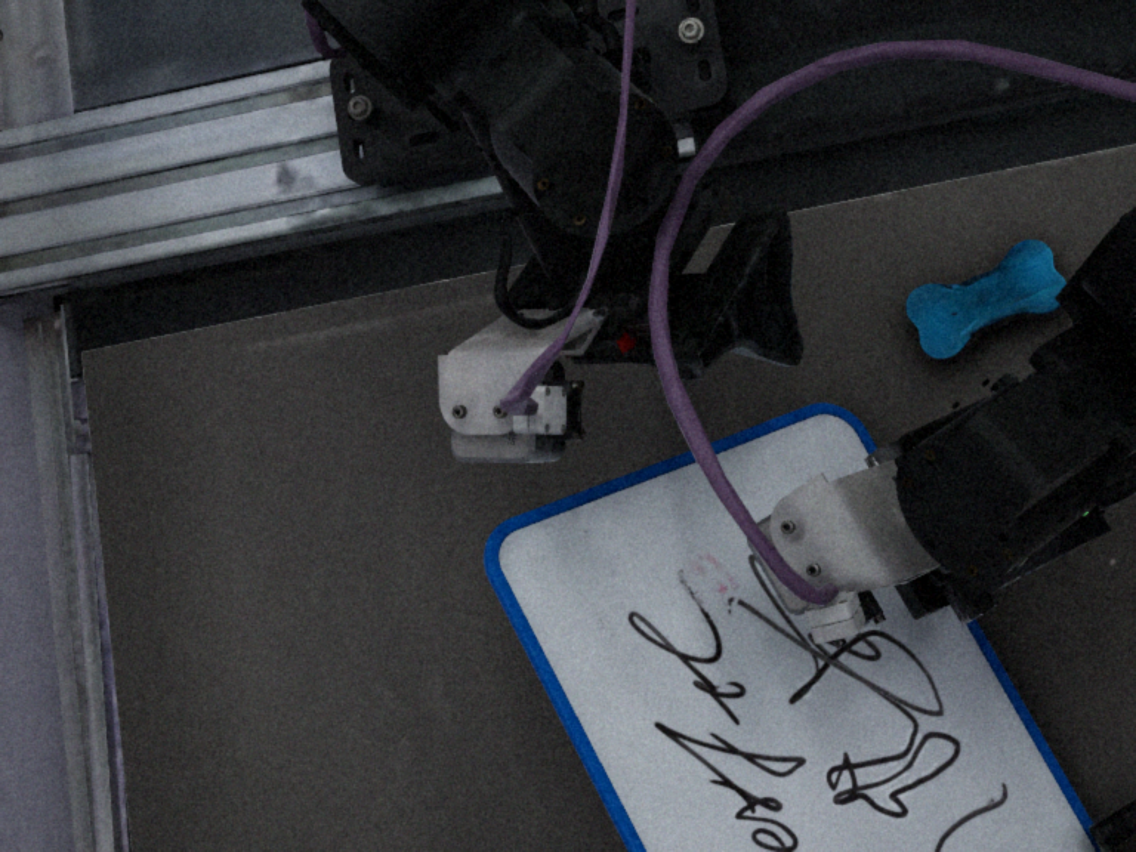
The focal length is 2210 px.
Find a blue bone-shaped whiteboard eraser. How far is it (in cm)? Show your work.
Pixel: (951, 308)
Endpoints: (918, 333), (1056, 272)
Apparent span = √((1056 - 918)² + (333 - 272)²) = 151 px
Physical span ≈ 6.9 cm
Depth = focal length × physical span / apparent span = 2210 × 6.9 / 151 = 101.0 cm
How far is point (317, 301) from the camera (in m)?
1.171
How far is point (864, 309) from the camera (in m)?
1.071
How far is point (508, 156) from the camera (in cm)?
82.5
